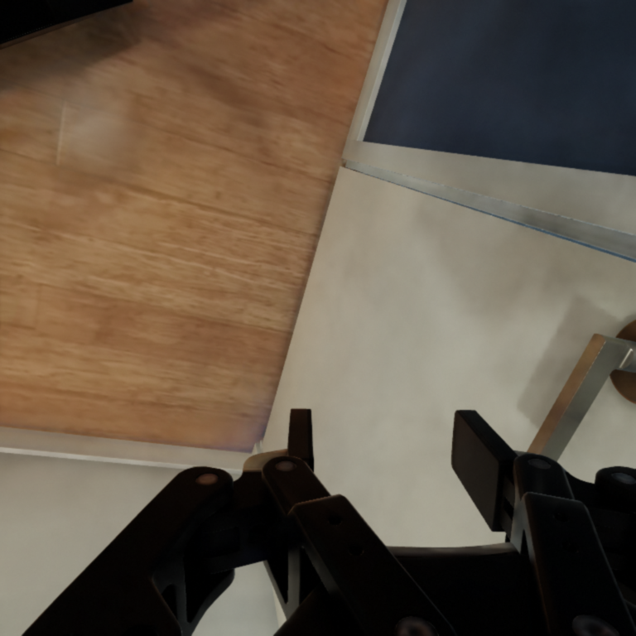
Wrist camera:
Input: Depth of the spot at pixel (138, 257) from the viewer, in inches?
Output: 44.9
Input: Along the viewing direction, how far away is the spot at pixel (40, 290), in inches?
Output: 43.9
Input: Which of the two, the spot at pixel (378, 80) or the spot at pixel (166, 331), is further from the camera?
Output: spot at pixel (166, 331)
